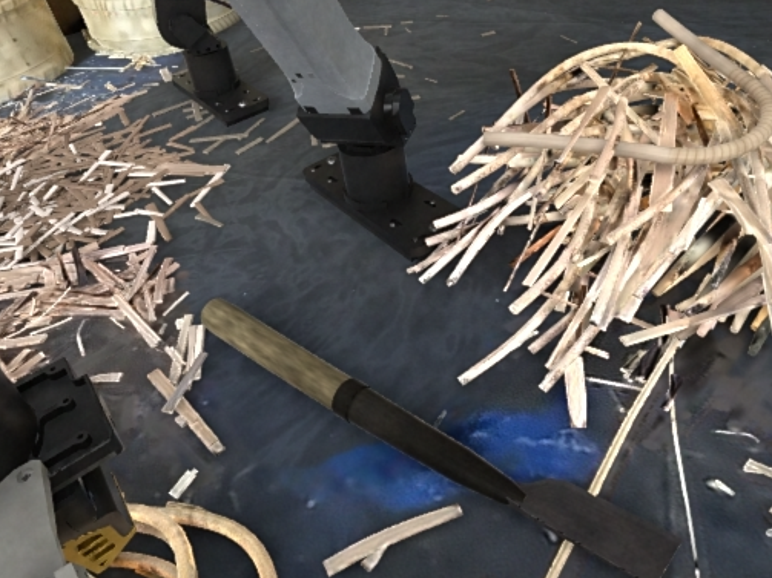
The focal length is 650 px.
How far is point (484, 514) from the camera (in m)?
0.38
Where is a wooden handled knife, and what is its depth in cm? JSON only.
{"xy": [550, 502], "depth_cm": 37.2}
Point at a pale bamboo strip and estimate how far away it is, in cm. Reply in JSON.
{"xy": [548, 80], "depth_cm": 50.1}
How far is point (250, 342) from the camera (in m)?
0.48
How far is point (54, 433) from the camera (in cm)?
25.3
